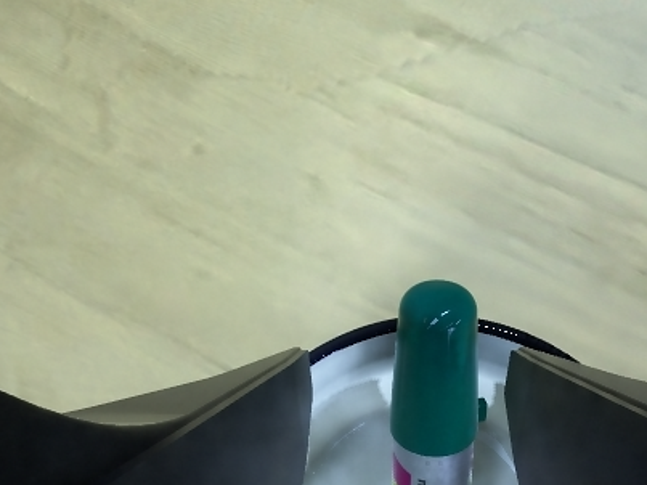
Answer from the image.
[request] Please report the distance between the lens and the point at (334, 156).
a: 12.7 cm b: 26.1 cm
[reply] b
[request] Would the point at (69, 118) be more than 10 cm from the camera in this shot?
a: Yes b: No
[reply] a
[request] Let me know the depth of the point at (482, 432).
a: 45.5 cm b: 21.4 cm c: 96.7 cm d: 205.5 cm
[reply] b
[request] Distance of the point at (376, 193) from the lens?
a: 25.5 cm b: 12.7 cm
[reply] a
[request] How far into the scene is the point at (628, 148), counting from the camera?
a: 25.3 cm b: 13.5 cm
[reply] a
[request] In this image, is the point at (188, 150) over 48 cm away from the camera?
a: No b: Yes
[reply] a
